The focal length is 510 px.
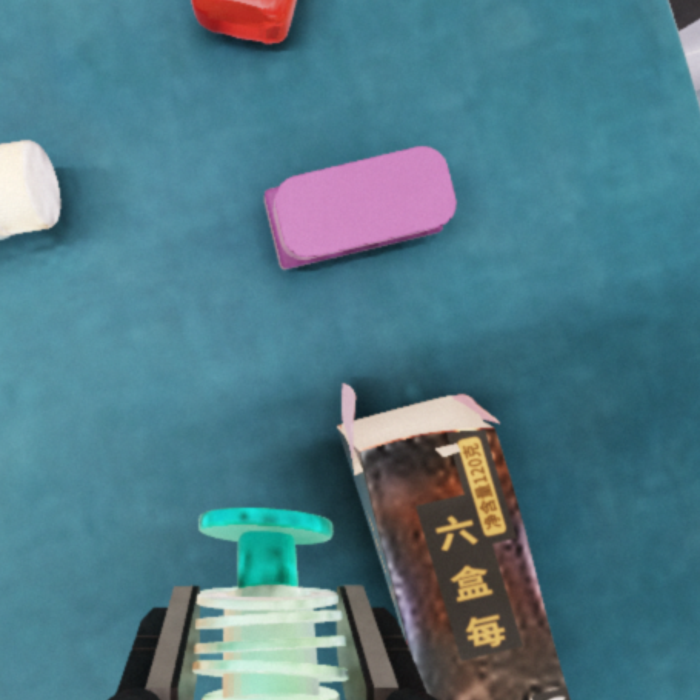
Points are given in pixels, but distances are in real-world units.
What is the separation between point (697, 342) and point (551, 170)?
0.095m

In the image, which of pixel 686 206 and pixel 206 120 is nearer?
pixel 206 120

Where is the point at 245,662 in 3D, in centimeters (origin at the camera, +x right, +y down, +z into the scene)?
(-2.6, 6.8, 12.7)

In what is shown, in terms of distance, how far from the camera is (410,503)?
0.646 feet

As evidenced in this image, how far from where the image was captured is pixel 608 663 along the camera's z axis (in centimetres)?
26.0

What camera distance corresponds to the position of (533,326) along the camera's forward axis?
0.235m

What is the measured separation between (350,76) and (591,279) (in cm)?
13.4

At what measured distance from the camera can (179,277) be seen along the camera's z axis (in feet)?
0.670

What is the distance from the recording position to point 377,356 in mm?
224

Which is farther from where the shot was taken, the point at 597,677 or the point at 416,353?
the point at 597,677

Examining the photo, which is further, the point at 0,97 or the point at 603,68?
the point at 603,68

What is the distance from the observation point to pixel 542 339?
9.30 inches

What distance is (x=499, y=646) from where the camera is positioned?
209mm

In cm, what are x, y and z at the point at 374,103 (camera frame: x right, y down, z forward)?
(1.0, -10.7, 20.9)

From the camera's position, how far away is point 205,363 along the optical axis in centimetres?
21.1

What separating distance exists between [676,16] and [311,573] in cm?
48.3

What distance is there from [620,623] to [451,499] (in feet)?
0.364
